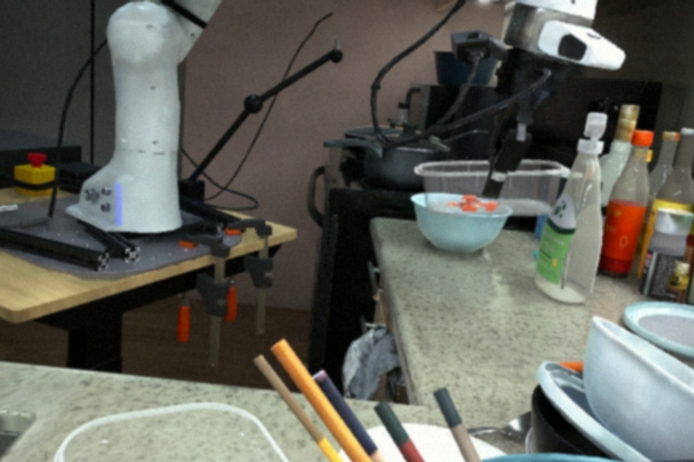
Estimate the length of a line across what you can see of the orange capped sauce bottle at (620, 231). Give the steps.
True span ≈ 22.4 cm
Edges: (610, 278), (640, 146)
Apparent span = √((640 - 610)² + (278 - 146)²) = 135 px
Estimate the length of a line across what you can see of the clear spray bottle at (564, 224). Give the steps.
True span ≈ 8.6 cm
Edges: (545, 221), (601, 232)
Apparent span = √((601 - 545)² + (232 - 221)²) = 57 px
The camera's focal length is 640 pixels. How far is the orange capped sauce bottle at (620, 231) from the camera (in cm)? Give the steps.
Distance from the camera = focal length × true span / apparent span = 640 × 22.4 / 135 = 106.2 cm
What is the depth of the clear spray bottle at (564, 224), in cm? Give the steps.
Distance from the camera = focal length × true span / apparent span = 640 × 8.6 / 57 = 96.6 cm
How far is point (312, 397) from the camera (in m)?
0.285
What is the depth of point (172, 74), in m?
1.075
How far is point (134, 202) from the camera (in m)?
1.120
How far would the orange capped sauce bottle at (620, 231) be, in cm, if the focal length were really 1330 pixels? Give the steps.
Distance from the camera = focal length × true span / apparent span = 1330 × 22.4 / 135 = 220.7 cm
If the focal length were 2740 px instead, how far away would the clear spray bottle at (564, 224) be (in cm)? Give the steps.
Distance from the camera = focal length × true span / apparent span = 2740 × 8.6 / 57 = 413.4 cm
